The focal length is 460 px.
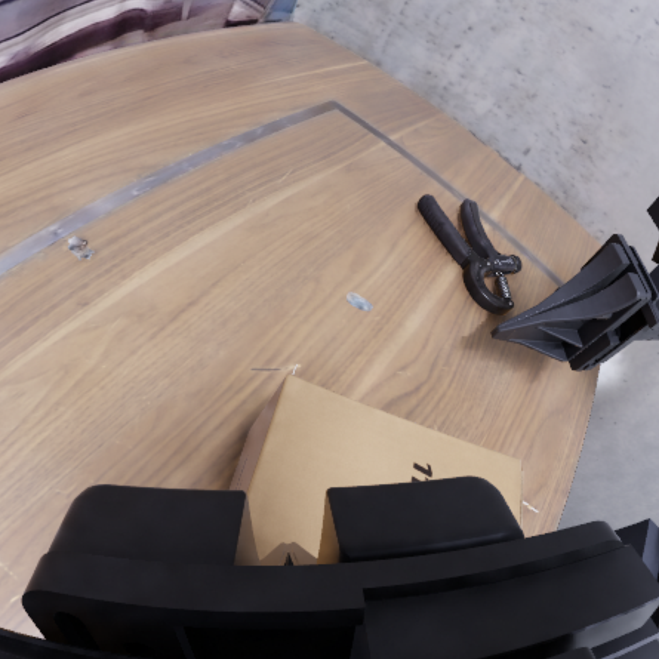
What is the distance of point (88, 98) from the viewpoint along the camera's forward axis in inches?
16.01

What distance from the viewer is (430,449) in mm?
231

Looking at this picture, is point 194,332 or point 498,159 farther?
point 498,159

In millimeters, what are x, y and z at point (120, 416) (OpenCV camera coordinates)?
(-130, 56, 261)

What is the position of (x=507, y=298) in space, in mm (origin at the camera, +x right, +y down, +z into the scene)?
(192, -32, 465)

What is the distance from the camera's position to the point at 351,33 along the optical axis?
0.72 m

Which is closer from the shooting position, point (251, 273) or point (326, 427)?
point (326, 427)

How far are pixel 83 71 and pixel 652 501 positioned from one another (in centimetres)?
139.8

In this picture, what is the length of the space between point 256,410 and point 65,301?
0.16 meters

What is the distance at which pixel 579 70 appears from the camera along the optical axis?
54.9 centimetres

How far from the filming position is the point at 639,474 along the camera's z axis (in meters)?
0.87

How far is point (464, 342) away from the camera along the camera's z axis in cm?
41.3

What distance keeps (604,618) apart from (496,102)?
78.9 centimetres

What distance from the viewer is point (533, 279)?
0.52 metres

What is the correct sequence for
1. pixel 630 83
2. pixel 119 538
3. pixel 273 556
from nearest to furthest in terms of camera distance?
1. pixel 119 538
2. pixel 273 556
3. pixel 630 83

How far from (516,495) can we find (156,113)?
1.587 ft

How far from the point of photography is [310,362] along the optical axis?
13.31 inches
